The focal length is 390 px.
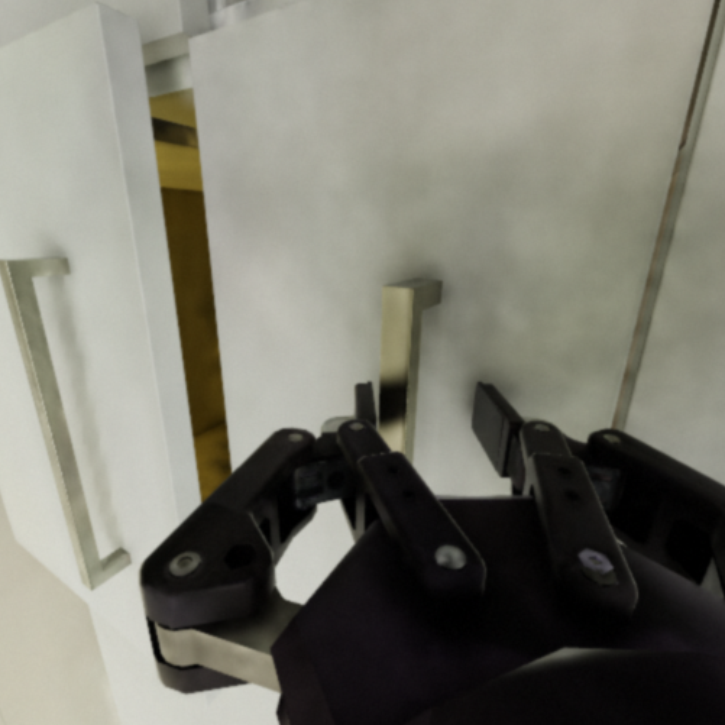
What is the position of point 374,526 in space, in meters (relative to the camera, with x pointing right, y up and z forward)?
(0.003, -0.038, 0.091)

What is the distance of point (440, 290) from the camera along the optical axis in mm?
164

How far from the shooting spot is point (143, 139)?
19.5cm

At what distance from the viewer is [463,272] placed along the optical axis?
16.1 cm

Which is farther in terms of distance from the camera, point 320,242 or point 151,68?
point 151,68

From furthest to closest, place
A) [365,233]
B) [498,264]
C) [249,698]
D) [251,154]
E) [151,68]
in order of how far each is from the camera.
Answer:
[249,698], [151,68], [251,154], [365,233], [498,264]

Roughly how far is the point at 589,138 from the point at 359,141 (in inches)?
3.46

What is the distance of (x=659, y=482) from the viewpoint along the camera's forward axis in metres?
0.10

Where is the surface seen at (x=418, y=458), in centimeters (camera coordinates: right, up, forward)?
(2.8, -4.8, 19.6)

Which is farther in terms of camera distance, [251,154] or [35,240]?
[35,240]

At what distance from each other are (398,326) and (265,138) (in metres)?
0.12

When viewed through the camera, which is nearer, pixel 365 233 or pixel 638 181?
pixel 638 181

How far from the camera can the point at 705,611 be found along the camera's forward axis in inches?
2.66

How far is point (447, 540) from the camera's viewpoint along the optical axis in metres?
0.07

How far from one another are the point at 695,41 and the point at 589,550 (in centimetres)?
14.1

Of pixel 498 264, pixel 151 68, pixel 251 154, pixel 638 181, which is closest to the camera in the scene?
pixel 638 181

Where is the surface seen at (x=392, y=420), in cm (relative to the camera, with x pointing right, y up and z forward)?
(1.2, -2.4, 16.0)

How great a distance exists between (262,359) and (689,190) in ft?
0.66

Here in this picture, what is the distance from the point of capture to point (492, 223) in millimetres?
150

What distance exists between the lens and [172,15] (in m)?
0.20

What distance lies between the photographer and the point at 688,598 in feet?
0.23

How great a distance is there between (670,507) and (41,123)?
323 mm

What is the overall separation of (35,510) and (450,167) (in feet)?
1.64
